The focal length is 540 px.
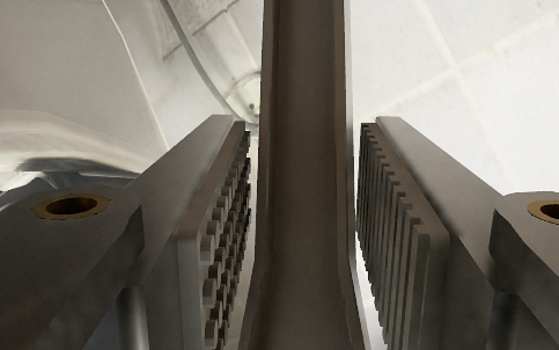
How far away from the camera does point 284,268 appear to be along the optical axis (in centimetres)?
8.9

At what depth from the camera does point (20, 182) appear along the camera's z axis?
1.434 feet

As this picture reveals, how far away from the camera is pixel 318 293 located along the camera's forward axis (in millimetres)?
86

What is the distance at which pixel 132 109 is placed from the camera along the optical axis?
0.489m

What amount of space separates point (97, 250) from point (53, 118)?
0.412 metres

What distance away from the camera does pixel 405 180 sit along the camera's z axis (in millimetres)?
70

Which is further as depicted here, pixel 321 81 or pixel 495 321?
pixel 321 81

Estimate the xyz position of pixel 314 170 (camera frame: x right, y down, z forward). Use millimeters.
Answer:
(6, -1, 93)

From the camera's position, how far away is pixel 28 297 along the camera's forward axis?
0.102 ft

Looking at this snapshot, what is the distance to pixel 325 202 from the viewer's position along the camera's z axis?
90 mm

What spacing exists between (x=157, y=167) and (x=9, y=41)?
40.2 cm

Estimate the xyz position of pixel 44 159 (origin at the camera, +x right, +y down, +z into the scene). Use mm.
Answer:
(-176, -12, 411)

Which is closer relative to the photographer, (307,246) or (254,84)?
(307,246)

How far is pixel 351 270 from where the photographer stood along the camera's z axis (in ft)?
0.269

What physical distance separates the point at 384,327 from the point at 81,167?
402mm

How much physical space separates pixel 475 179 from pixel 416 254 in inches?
0.71

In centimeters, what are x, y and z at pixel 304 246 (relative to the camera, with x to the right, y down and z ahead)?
(0.4, 1.2, 8.9)

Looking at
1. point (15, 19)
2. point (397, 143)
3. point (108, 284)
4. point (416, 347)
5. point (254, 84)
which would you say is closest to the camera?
point (108, 284)

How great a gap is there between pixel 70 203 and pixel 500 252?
0.118 ft

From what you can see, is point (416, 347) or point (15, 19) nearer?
point (416, 347)

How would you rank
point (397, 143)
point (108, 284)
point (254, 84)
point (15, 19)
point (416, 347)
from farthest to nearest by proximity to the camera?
point (254, 84) → point (15, 19) → point (397, 143) → point (416, 347) → point (108, 284)

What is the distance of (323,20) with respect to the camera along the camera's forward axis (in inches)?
3.97

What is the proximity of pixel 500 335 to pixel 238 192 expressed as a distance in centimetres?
5.0
